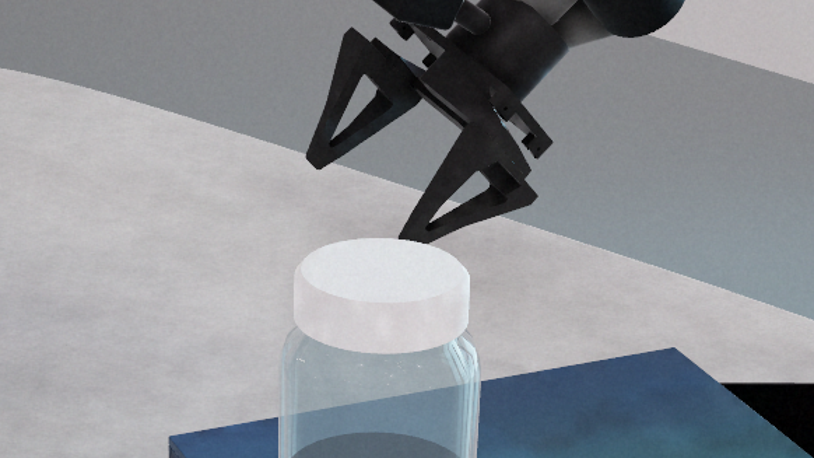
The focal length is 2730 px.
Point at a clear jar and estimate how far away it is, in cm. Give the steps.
Position in the image: (390, 454)
Endpoints: (278, 424), (478, 430)
Size in pixels = √((478 - 278)² + (430 - 424)²) = 200 px
Physical size ≈ 7.8 cm
Distance = focal length · physical size / size in pixels = 2730 · 7.8 / 200 = 106.5 cm
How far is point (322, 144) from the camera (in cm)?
157.3
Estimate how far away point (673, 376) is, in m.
1.212
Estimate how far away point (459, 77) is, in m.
1.518
